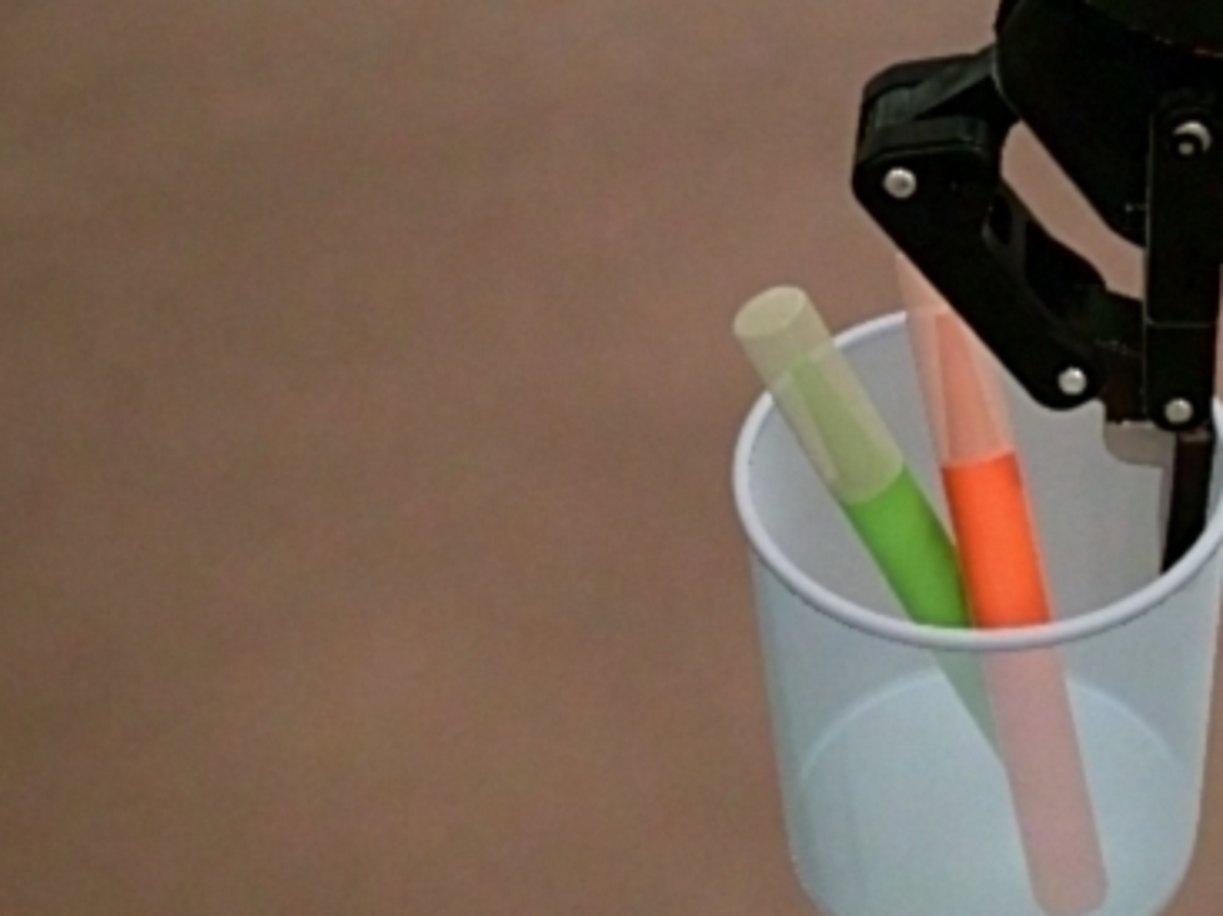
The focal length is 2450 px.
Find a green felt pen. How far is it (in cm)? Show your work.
Position in the image: (927, 593)
Endpoints: (825, 485), (895, 442)
Span in pixels = sqrt((895 - 825)^2 + (485 - 442)^2) = 82 px
Real span: about 1.5 cm
Depth = focal length * real span / span in pixels = 2450 * 1.5 / 82 = 44.8 cm
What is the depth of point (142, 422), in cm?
74.4
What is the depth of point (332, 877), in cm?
61.8
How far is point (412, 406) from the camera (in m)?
0.750
